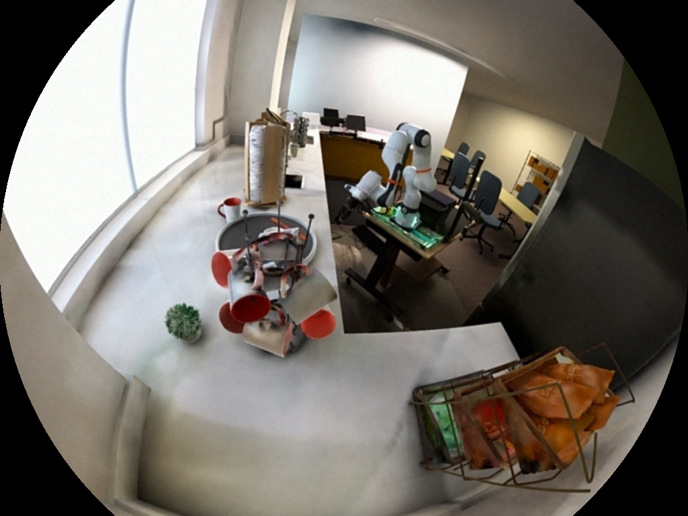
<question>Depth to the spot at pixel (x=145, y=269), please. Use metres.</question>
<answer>0.753 m.</answer>
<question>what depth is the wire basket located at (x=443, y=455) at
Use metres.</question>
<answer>0.403 m.</answer>
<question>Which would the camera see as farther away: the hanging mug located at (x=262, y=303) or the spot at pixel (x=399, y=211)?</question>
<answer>The spot at pixel (x=399, y=211).</answer>
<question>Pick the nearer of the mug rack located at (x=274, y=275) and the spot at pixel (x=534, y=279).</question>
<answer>The mug rack located at (x=274, y=275).</answer>
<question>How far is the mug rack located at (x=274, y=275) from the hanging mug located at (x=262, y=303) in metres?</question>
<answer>0.089 m.</answer>
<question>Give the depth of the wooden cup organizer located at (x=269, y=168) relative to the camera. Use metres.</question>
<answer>1.136 m.</answer>
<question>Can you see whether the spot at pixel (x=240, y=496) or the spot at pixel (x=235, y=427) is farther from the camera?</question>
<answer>The spot at pixel (x=235, y=427).</answer>
